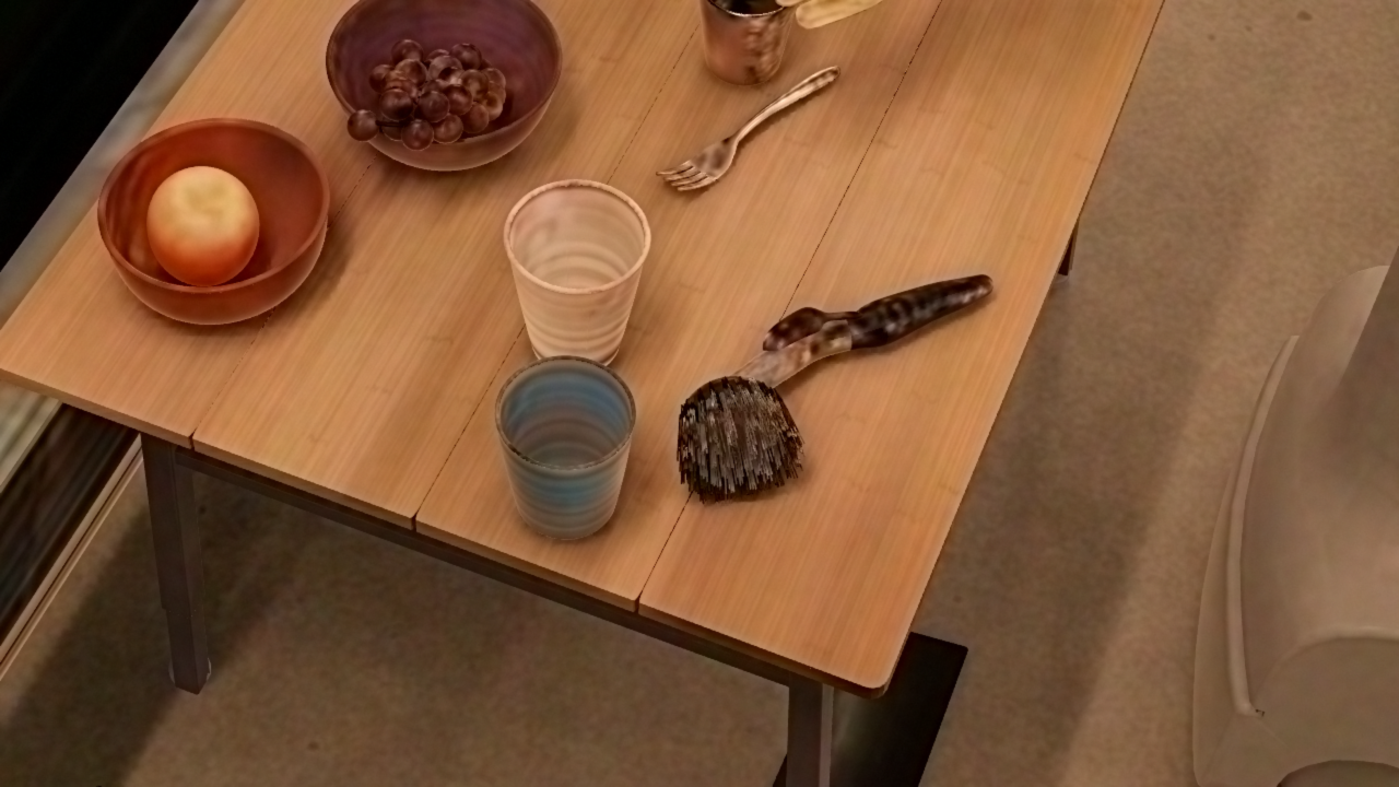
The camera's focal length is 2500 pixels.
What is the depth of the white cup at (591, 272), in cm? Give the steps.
Physical size ≈ 7.8 cm
Endpoints: (511, 264), (640, 277)
Apparent size = √((640 − 511)² + (277 − 264)²) = 130 px
Depth = focal length × physical size ÷ apparent size = 2500 × 7.8 ÷ 130 = 150.0 cm
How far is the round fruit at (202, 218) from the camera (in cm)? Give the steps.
Physical size ≈ 7.5 cm
Endpoints: (202, 166), (202, 286)
Apparent size = 286 − 166 = 120 px
Depth = focal length × physical size ÷ apparent size = 2500 × 7.5 ÷ 120 = 156.2 cm
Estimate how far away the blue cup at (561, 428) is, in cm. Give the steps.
Physical size ≈ 10.9 cm
Endpoints: (540, 533), (577, 356)
Apparent size = √((577 − 540)² + (533 − 356)²) = 181 px
Depth = focal length × physical size ÷ apparent size = 2500 × 10.9 ÷ 181 = 150.6 cm
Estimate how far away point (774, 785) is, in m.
1.911
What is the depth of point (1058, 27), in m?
1.780
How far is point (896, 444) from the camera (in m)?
1.554
